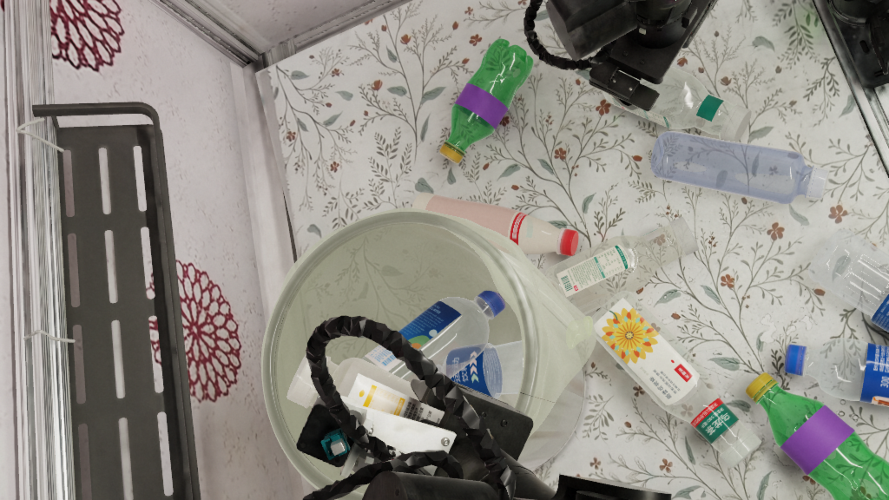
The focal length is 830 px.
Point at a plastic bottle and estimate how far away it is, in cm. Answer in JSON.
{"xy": [674, 386], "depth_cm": 83.7}
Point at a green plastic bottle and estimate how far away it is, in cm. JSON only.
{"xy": [817, 438], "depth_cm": 77.7}
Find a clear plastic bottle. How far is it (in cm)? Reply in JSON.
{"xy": [842, 365], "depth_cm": 78.6}
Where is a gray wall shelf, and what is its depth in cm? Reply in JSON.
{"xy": [108, 484], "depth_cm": 69.9}
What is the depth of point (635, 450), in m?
0.898
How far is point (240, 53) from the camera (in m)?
1.235
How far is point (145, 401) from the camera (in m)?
0.733
